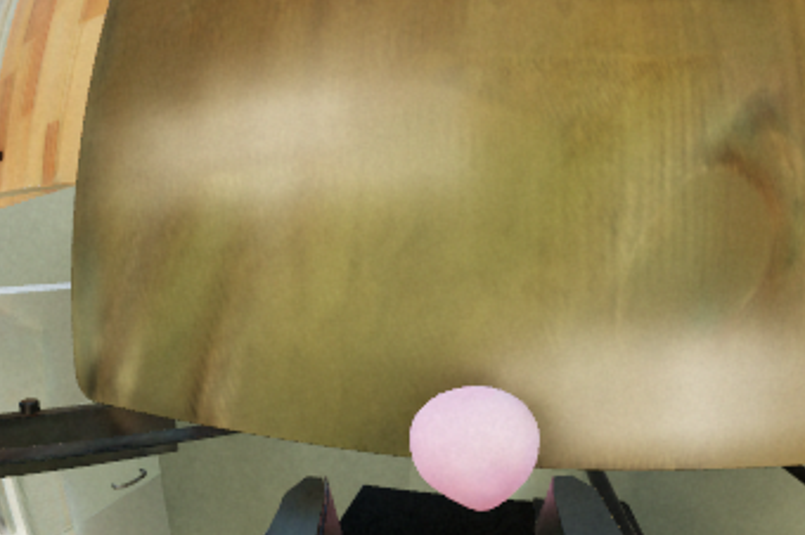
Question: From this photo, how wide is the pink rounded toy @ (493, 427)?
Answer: roughly 4.0 centimeters

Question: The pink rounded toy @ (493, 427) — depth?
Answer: roughly 13.4 centimeters

